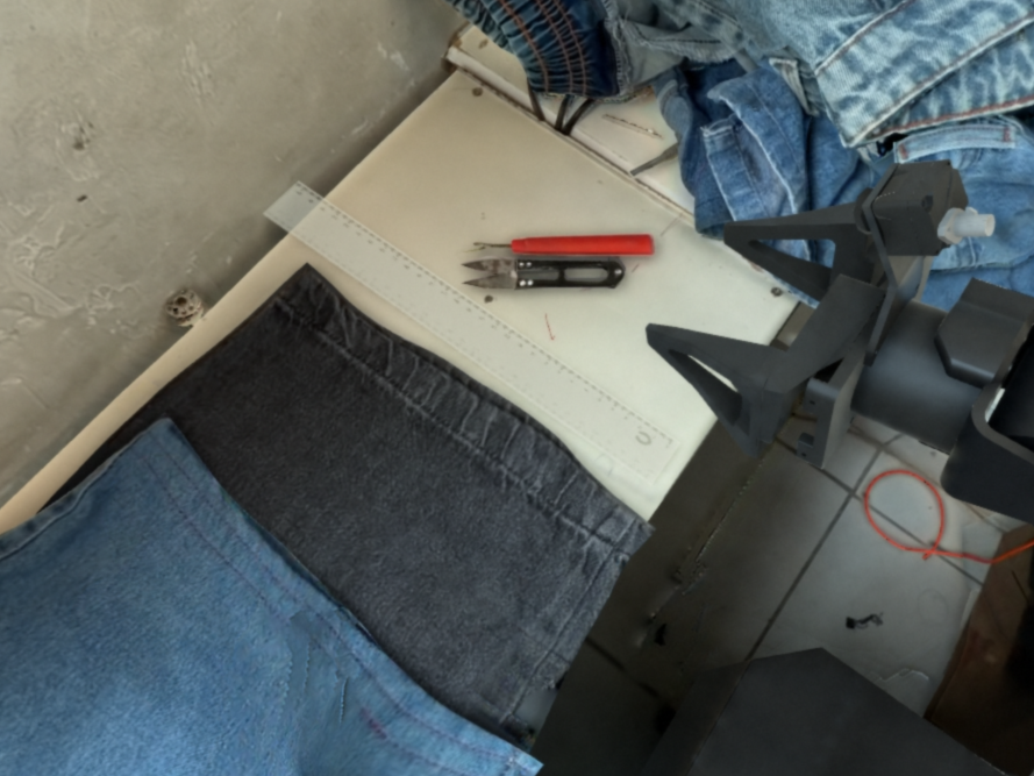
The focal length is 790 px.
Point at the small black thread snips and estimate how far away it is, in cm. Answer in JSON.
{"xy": [536, 265], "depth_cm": 51.0}
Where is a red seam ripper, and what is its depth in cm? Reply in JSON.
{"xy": [647, 242], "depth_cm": 51.8}
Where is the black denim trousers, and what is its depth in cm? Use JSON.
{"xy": [460, 583], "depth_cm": 43.4}
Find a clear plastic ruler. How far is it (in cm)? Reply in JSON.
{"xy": [620, 445], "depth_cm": 47.3}
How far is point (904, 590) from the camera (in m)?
1.220
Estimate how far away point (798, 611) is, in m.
1.194
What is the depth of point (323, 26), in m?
0.453
